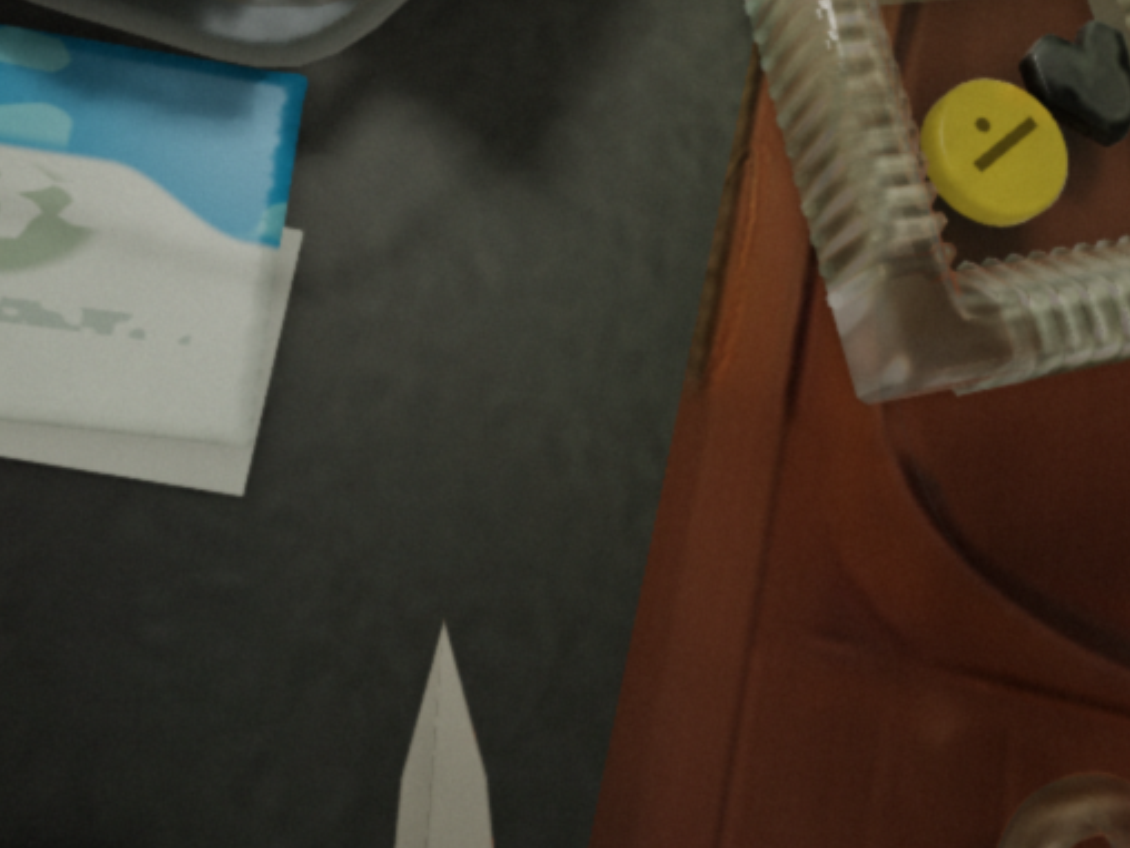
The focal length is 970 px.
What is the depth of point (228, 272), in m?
0.26
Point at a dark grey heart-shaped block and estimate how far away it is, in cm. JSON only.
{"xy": [1068, 83], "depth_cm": 31.2}
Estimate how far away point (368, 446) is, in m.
0.26
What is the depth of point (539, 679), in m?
0.26
